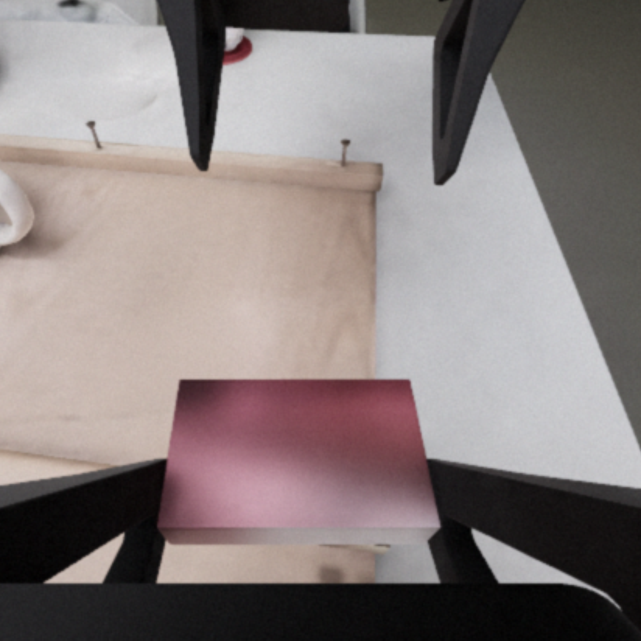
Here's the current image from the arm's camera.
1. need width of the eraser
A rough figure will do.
0.04m.
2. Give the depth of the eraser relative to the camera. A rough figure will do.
0.10m.
